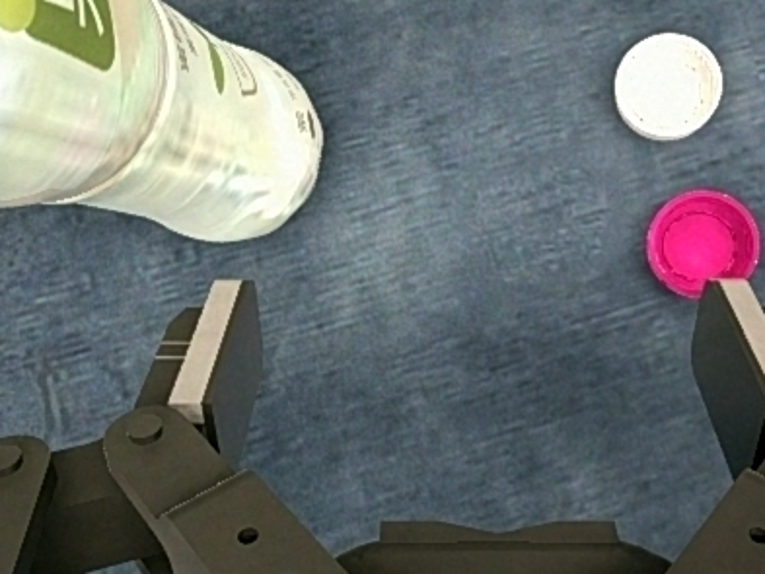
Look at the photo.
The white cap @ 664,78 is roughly 3.3 cm across.
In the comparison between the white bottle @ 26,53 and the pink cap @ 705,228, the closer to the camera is the white bottle.
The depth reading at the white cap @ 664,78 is 29.2 cm.
